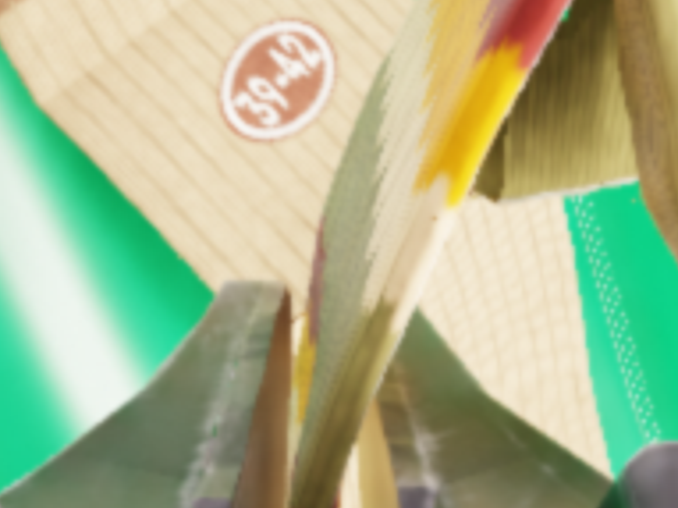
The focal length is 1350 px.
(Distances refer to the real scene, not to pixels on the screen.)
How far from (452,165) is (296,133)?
131 millimetres

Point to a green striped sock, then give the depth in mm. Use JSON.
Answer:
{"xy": [555, 94], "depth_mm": 115}

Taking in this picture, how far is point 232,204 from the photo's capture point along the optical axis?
0.214m

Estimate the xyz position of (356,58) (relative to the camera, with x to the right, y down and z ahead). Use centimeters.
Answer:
(0.3, -3.4, 23.4)

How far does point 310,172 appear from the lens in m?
0.222

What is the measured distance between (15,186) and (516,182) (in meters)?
0.114

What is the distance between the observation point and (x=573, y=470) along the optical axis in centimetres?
9.2

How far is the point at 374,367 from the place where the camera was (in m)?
0.103

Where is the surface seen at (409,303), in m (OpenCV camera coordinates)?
(0.005, 0.004, 0.100)

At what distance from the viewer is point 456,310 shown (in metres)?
0.241

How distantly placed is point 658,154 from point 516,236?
15.2 centimetres

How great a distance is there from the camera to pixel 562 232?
0.256m

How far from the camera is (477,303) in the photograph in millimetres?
244

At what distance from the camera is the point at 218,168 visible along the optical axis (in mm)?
215
